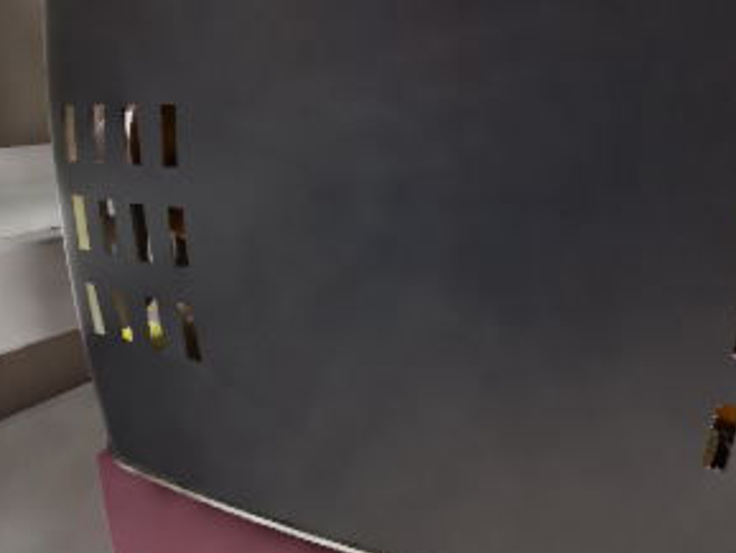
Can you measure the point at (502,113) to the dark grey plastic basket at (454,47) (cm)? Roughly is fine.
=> 2
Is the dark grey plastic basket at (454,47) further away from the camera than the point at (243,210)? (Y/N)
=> N
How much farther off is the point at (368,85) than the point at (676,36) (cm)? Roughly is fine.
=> 4
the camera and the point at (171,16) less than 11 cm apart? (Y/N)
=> N
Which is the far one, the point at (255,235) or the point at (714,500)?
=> point at (255,235)
